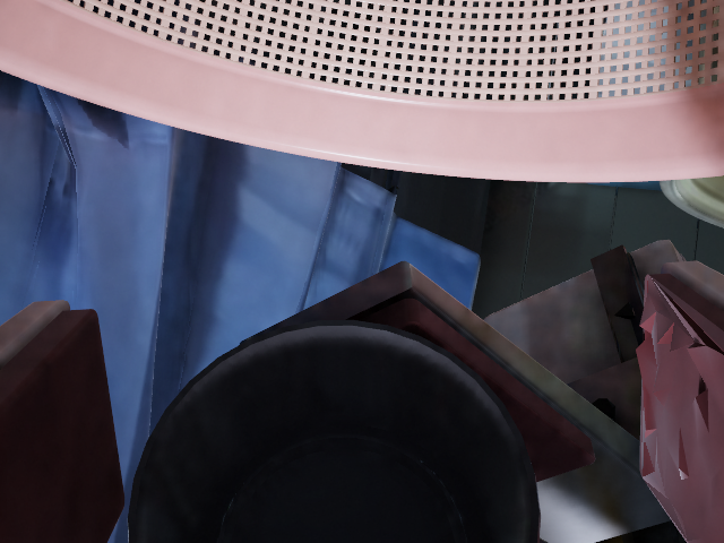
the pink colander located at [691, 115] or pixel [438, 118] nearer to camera The pink colander located at [691, 115]
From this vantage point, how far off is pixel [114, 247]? 417 mm
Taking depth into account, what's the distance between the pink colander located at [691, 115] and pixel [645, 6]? 59 mm
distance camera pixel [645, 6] 390 mm
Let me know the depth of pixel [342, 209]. 637 mm
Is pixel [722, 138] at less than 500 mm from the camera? Yes
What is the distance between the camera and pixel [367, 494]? 87 mm
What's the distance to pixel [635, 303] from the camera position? 160 mm
